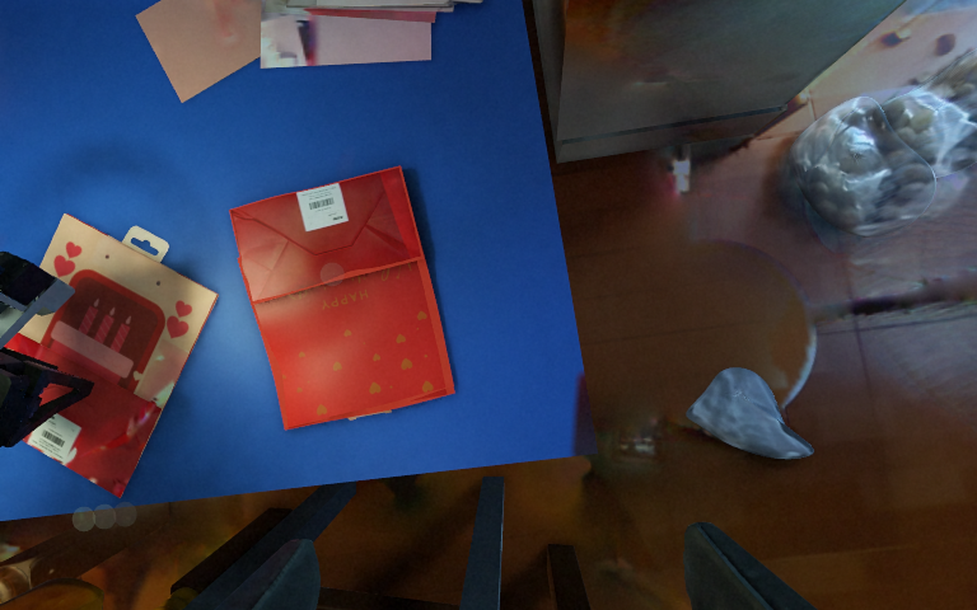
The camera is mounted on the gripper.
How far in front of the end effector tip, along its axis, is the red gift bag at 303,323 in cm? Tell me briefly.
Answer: 33.6 cm forward.
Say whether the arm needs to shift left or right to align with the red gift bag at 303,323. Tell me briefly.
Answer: The red gift bag at 303,323? left.
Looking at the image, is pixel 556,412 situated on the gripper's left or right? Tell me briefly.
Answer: Going by the photo, right.
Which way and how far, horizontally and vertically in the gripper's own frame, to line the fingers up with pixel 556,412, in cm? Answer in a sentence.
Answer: To line the gripper up with pixel 556,412 in its own frame, it should move 7.1 cm right and 18.4 cm down.
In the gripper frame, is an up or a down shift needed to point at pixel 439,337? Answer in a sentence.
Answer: To aim directly at pixel 439,337, the end effector must shift, in its own frame, down.
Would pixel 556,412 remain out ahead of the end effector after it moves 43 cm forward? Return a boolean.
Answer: false
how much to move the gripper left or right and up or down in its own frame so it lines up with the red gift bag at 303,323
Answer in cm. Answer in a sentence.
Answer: Move the gripper 18.5 cm left and 10.5 cm down.
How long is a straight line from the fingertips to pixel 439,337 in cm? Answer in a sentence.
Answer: The gap is 34.9 cm.
